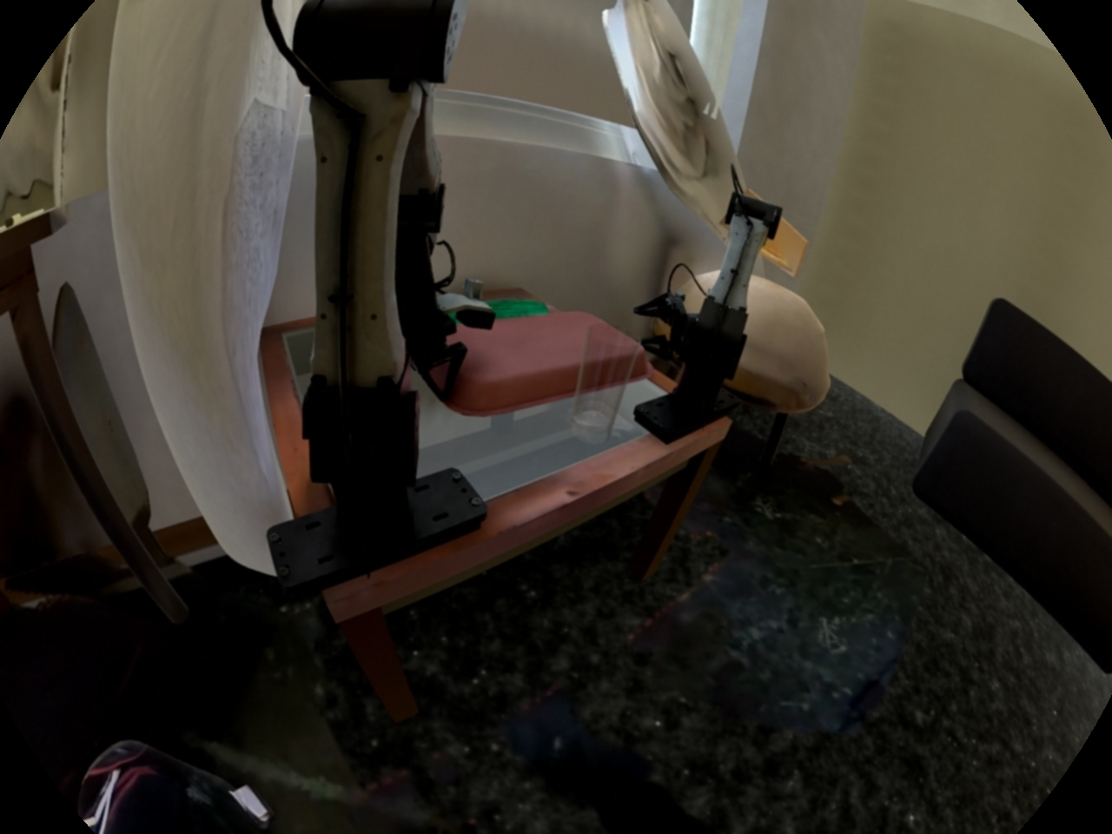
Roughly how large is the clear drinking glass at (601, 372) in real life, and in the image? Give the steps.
True span ≈ 14.6 cm
Edges: (579, 439), (617, 325)
Apparent span = √((617 − 579)² + (439 − 325)²) = 120 px
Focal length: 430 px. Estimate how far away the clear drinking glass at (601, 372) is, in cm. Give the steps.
Depth = focal length × true span ÷ apparent span = 430 × 14.6 ÷ 120 = 52.3 cm
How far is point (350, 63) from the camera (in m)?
0.16
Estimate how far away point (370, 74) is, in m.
0.17
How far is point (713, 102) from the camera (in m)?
0.82
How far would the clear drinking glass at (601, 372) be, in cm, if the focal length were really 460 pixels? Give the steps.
Depth = focal length × true span ÷ apparent span = 460 × 14.6 ÷ 120 = 56.0 cm
